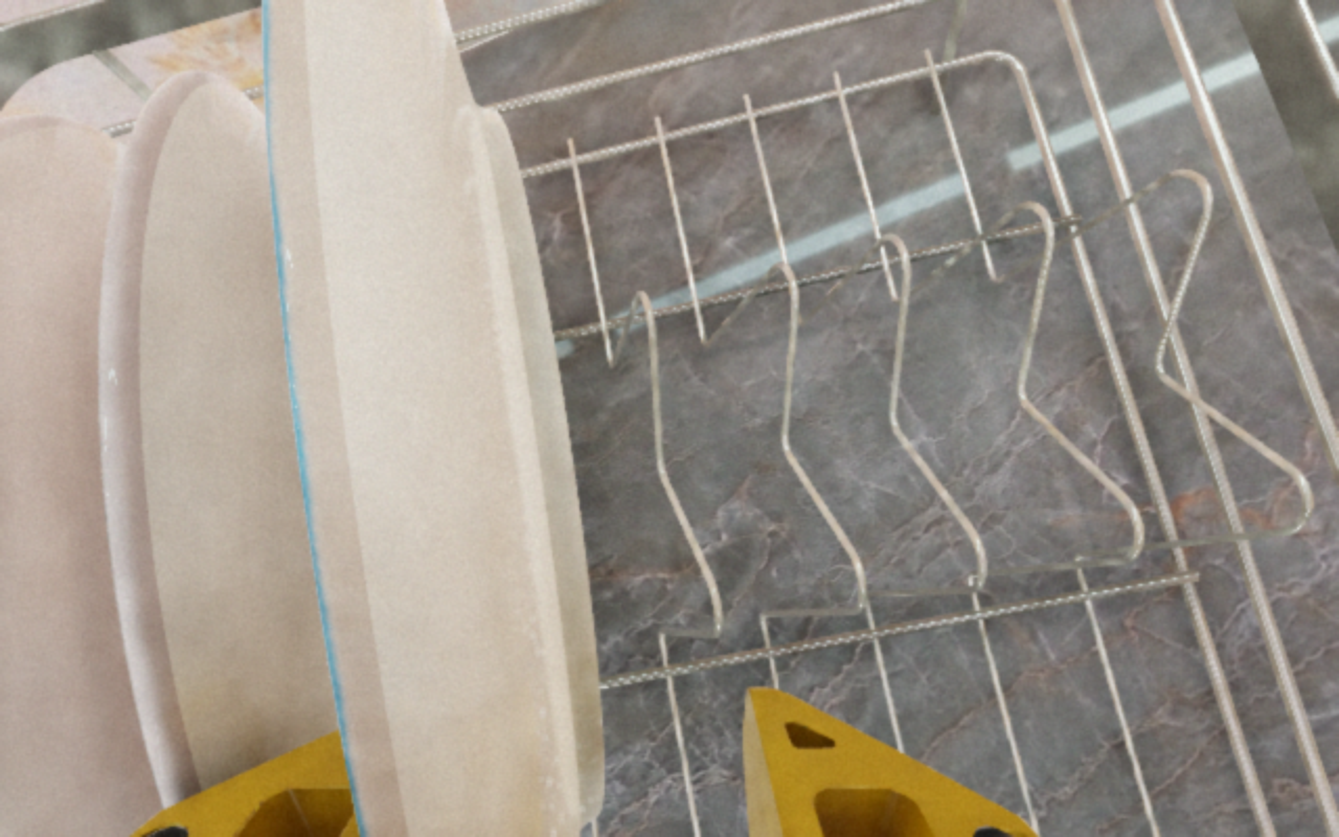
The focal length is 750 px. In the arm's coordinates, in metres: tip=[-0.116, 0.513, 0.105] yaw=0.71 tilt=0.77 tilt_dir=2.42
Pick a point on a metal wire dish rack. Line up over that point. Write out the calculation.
Metal wire dish rack: pixel (1312, 760)
Spot straight below the gripper: (697, 621)
Offset right in the picture ~ 0.148 m
Offset up in the picture ~ -0.024 m
Picture right, in the arm's axes = (cos(yaw), sin(yaw)) = (cos(0.71), sin(0.71)) = (0.758, 0.652)
Picture up, in the arm's axes = (-sin(yaw), cos(yaw)) = (-0.652, 0.758)
Move = offset right * picture right + offset up * picture up = 0.148 * (0.758, 0.652) + (-0.024) * (-0.652, 0.758) = (0.128, 0.078) m
Target = tip + move = (-0.116, 0.513) + (0.128, 0.078) = (0.012, 0.591) m
Distance to move = sqrt(0.128**2 + 0.078**2) = 0.150 m
Lined up before the move (within 0.02 m)? 0.150 >= 0.02, so no
